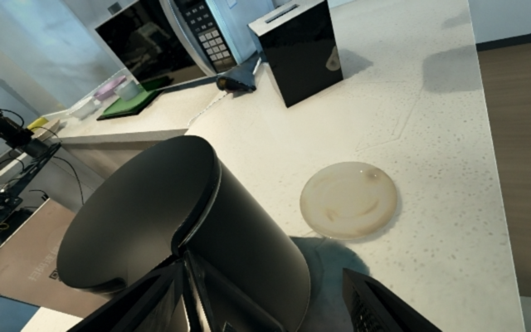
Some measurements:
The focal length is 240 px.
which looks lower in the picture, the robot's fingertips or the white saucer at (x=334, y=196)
The robot's fingertips.
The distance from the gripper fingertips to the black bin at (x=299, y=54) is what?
446 mm.
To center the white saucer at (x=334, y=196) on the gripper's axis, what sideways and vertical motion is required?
Right by 92 mm; down by 32 mm.
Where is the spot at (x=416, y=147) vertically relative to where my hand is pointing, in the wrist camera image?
Up by 30 mm.
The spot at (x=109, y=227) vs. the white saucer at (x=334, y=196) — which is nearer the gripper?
The spot at (x=109, y=227).
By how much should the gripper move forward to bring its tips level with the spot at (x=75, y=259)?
56 mm.
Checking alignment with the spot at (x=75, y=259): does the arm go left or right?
Left.
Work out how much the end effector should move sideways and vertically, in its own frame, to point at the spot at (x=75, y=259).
Left by 105 mm; down by 24 mm.
